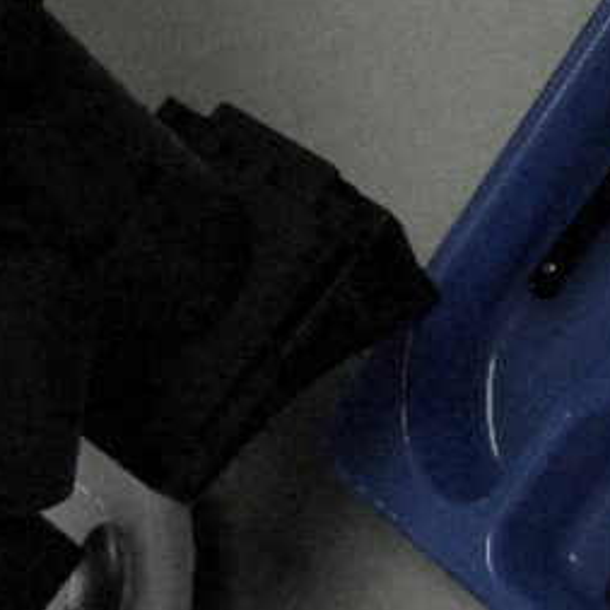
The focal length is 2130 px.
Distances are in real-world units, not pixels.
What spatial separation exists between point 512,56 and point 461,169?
4.6 cm

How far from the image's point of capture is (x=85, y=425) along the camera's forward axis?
23.17 inches

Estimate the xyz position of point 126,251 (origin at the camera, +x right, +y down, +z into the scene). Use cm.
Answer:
(-4.5, -1.3, 54.0)

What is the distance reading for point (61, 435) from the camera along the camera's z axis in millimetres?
482

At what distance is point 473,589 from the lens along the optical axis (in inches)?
28.28

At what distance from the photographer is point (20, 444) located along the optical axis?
1.543 feet

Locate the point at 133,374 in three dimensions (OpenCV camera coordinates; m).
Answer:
(-0.046, 0.019, 0.581)

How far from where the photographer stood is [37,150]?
1.649 feet

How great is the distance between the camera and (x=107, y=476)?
2.764 feet

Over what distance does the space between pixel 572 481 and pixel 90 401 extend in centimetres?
20.8

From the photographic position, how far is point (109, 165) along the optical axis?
0.522 m

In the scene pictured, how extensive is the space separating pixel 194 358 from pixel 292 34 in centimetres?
29.6

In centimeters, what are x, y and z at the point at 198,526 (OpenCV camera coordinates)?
(-4.1, 8.6, 83.2)

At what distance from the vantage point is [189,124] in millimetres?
619

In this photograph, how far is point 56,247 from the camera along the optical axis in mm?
510
